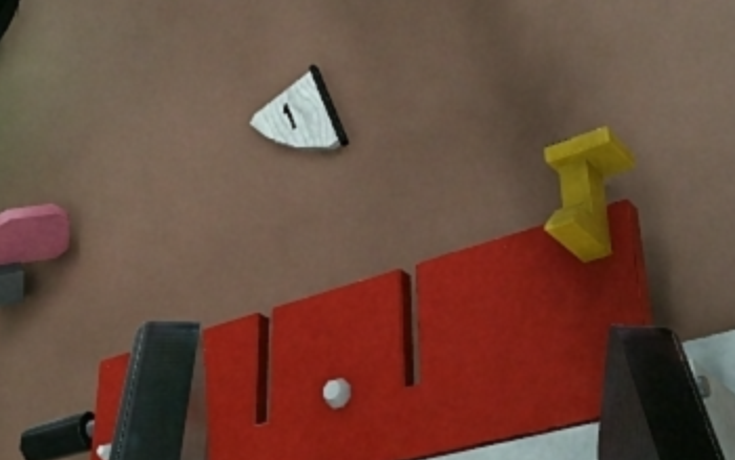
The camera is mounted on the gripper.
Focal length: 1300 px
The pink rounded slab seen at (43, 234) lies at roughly 83 centimeters from the camera.
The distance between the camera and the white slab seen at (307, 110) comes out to 76 centimeters.
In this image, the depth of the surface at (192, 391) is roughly 14 centimeters.
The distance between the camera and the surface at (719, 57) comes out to 62 centimeters.
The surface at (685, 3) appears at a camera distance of 65 centimeters.
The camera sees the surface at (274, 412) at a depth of 57 centimeters.
